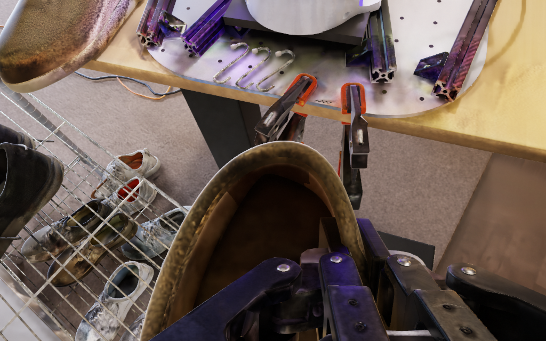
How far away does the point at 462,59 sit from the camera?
1.279ft

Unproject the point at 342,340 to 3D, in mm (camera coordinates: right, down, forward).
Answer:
(16, 38, 79)

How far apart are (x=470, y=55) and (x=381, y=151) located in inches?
35.62

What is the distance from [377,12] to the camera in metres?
0.434

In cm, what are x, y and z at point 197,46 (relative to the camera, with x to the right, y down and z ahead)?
(-9.2, -15.1, 43.3)

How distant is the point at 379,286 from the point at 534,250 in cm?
122.1

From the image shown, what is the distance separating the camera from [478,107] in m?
0.387

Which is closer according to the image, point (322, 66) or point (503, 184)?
point (322, 66)

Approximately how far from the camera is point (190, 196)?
125.6 cm

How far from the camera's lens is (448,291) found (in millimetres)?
99

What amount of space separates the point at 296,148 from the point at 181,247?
0.058 m

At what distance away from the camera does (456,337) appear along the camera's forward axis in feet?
0.267

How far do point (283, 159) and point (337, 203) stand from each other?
0.026 metres

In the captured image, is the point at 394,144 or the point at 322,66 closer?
the point at 322,66

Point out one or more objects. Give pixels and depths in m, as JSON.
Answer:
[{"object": "metal wire shelf rack", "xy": [47, 124], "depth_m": 1.024}, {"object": "metal hook", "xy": [278, 53], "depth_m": 0.432}]

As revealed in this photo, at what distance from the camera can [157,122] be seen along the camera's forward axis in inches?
56.07

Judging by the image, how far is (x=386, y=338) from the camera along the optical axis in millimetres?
80
